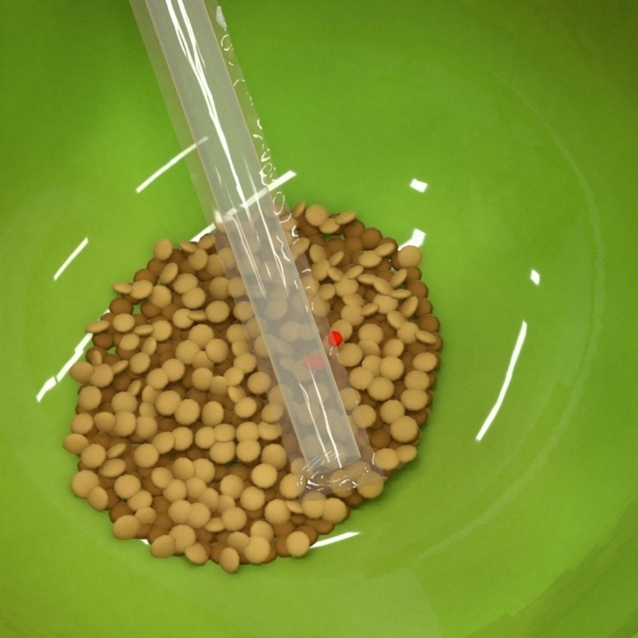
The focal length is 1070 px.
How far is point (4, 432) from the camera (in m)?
0.237
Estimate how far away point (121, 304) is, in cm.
26.3
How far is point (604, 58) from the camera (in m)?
0.235
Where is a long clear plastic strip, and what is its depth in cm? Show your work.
Position in the image: (215, 134)
Opposite edges: (217, 252), (295, 226)
Size in the image = √((295 − 217)² + (252 − 226)²) = 82 px
Actual size ≈ 1.8 cm
Distance from the camera = focal length × actual size ÷ size in the image = 1070 × 1.8 ÷ 82 = 23.5 cm
